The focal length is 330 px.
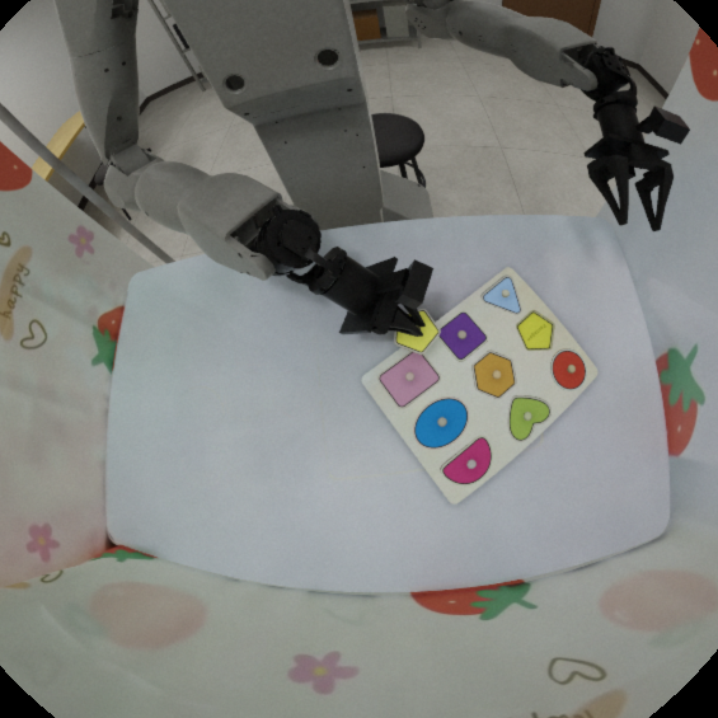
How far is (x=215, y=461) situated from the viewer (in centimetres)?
48.9

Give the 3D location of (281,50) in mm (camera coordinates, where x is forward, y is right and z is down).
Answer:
(245, -86, -350)

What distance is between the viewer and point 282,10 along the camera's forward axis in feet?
0.636

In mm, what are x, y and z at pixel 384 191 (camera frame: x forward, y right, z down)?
(926, 82, -523)

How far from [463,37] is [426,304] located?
505 millimetres

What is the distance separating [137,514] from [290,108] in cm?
75.3

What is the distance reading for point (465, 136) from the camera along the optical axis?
4.909 feet

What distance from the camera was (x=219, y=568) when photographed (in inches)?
17.34

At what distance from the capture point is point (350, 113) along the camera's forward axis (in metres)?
0.400

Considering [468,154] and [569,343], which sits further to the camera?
[468,154]

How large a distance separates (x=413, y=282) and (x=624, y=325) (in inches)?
16.74

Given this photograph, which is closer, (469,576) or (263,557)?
(469,576)

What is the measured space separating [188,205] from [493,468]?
530 mm

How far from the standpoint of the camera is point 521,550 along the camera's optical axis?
15.11 inches

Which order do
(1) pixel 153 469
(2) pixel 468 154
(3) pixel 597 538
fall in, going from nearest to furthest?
(3) pixel 597 538
(1) pixel 153 469
(2) pixel 468 154

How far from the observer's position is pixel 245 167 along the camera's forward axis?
5.526 feet

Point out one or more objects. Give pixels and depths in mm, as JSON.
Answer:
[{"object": "shape puzzle board", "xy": [539, 328], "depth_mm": 459}]

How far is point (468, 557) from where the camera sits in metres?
0.396
